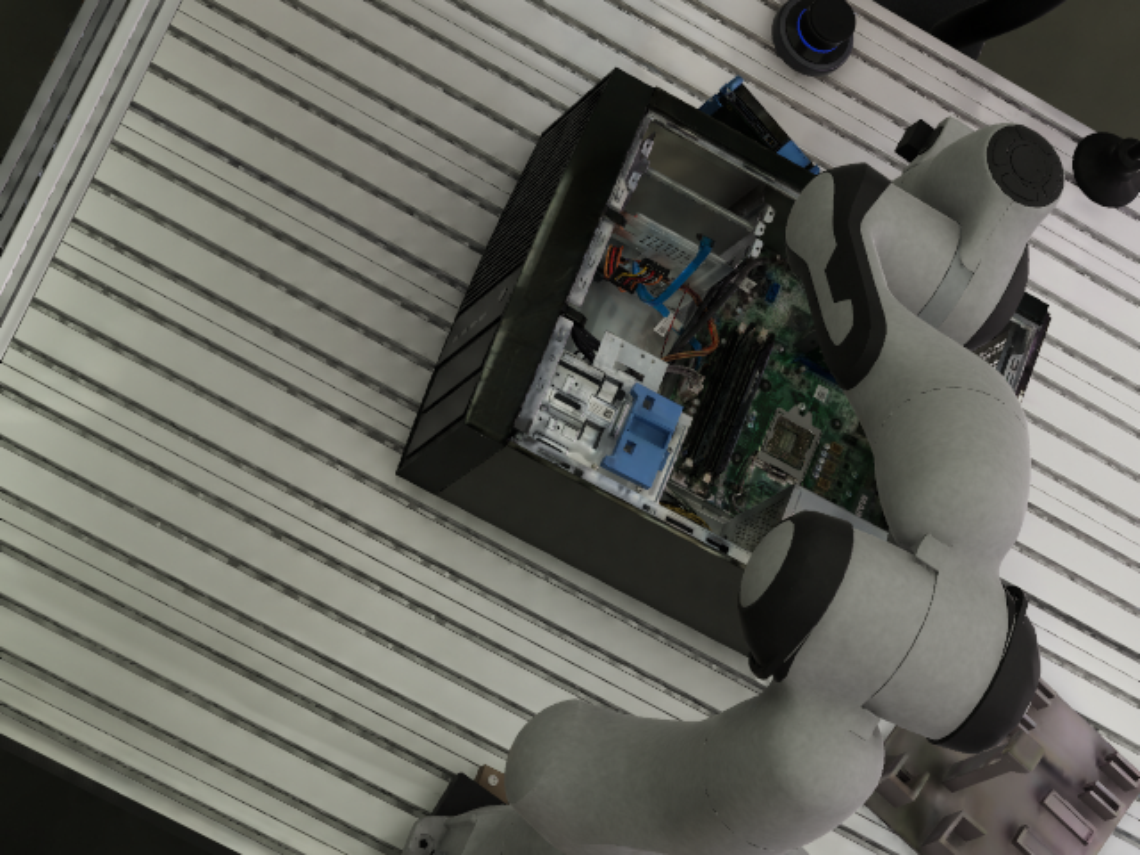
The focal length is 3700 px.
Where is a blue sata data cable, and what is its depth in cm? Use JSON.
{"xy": [702, 250], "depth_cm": 310.5}
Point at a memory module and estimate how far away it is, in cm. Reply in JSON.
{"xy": [711, 423], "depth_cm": 325.5}
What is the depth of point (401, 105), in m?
3.265
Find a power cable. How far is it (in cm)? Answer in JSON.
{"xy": [617, 275], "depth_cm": 313.4}
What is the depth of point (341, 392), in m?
3.174
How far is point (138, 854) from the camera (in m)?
3.781
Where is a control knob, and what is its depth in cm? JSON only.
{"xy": [823, 43], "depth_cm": 339.7}
